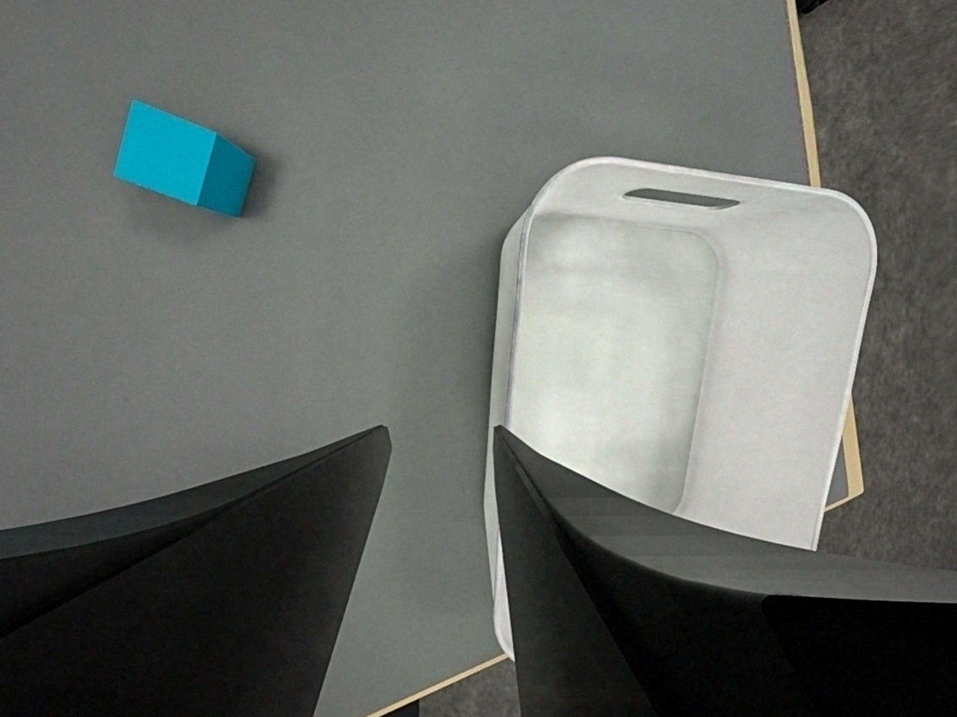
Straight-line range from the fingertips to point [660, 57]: 30 centimeters.
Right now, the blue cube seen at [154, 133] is 21 centimeters from the gripper tips.
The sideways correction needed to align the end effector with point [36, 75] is 24 centimeters to the left.
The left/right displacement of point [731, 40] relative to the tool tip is 20 centimeters to the right.
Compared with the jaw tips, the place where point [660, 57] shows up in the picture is higher.
